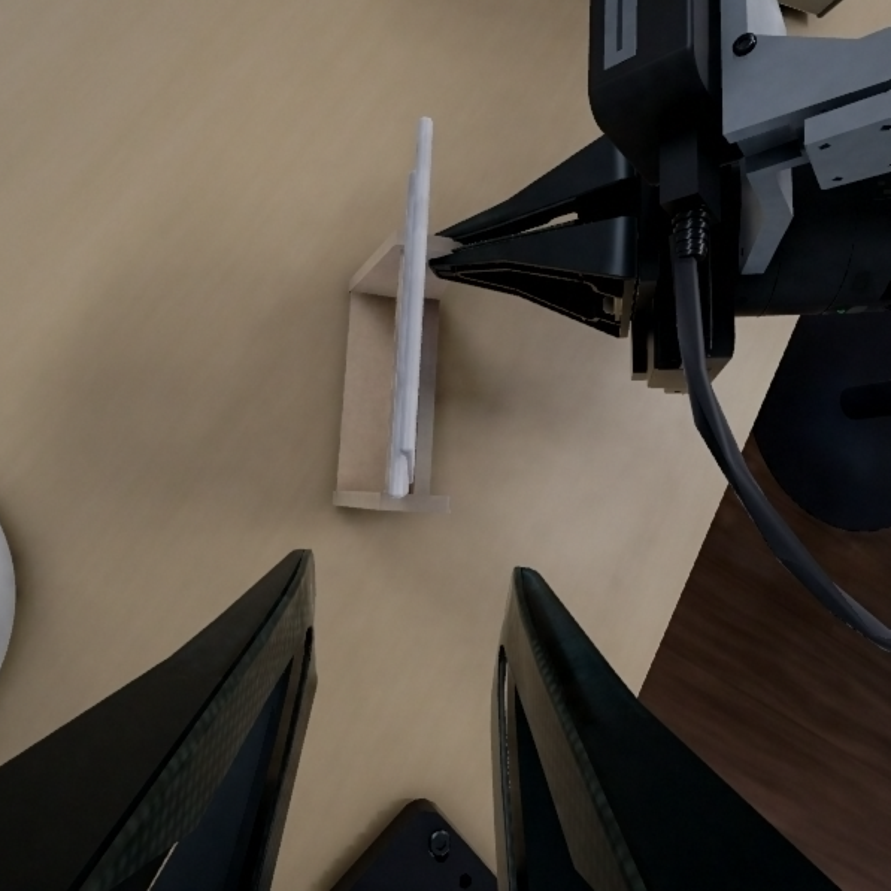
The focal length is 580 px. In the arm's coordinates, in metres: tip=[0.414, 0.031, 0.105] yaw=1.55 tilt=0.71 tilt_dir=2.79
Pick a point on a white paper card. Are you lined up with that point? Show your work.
White paper card: at (406, 418)
Going straight down, the gripper lands at: (314, 529)
Error right in the picture ≈ 0.003 m
Error up in the picture ≈ 0.032 m
Picture right, in the arm's axes = (cos(yaw), sin(yaw)) = (cos(1.55), sin(1.55)) = (0.021, 1.000)
Picture up, in the arm's axes = (-sin(yaw), cos(yaw)) = (-1.000, 0.021)
Move = error right × picture right + error up × picture up = 0.003 × (0.021, 1.000) + 0.032 × (-1.000, 0.021) = (-0.032, 0.004) m
New position = tip + move = (0.414, 0.031) + (-0.032, 0.004) = (0.382, 0.035) m
Length of the move = √((-0.032)² + 0.004²) = 0.032 m
Lined up (within 0.02 m)? 0.032 ≥ 0.02, so no
